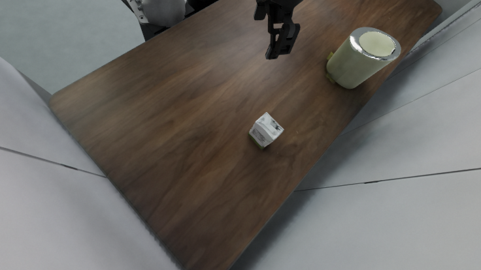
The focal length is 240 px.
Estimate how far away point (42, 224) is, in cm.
22.2
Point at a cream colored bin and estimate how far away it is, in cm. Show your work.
Pixel: (350, 68)
Edges: (348, 36), (374, 73)
Span in pixels = √((374 − 348)² + (73 − 36)²) = 45 px
Physical span ≈ 13.1 cm
Depth = focal length × physical span / span in pixels = 240 × 13.1 / 45 = 69.9 cm
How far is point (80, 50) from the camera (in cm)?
141.3
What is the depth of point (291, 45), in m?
0.371
